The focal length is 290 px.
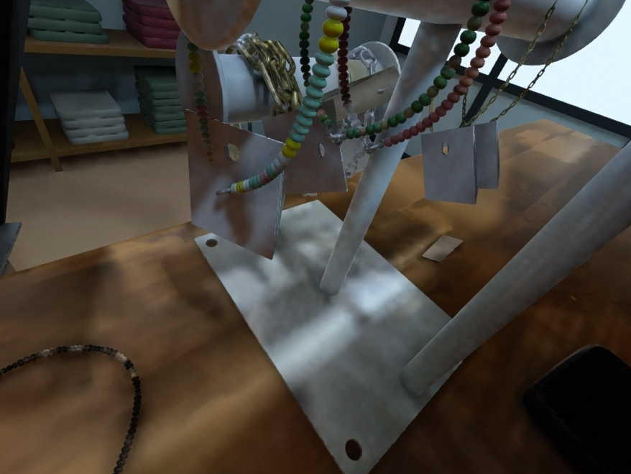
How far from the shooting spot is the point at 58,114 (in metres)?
1.286

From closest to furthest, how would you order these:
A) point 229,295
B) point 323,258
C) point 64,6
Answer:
point 229,295
point 323,258
point 64,6

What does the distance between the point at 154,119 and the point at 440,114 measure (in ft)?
6.161

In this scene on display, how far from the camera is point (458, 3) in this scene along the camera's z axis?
67mm

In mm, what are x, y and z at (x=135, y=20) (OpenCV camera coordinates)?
(-870, -1040, 1322)

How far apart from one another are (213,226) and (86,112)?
5.823 ft

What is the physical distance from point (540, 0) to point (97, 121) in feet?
5.995

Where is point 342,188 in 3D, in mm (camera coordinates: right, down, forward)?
(8, -16, 94)

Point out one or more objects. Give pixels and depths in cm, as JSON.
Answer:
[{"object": "thin gold chain", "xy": [507, 81], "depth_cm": 10.8}, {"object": "white display stand", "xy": [335, 299], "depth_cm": 15.9}]

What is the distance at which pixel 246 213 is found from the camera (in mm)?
76

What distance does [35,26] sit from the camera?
1063 mm

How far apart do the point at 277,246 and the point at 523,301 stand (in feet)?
0.414

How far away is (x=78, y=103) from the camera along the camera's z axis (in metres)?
1.367

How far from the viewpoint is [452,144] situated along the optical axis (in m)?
0.125

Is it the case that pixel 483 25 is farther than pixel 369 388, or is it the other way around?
pixel 369 388

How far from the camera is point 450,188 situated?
0.131 metres

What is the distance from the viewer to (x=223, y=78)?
0.299 ft

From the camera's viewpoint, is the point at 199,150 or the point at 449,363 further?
the point at 449,363
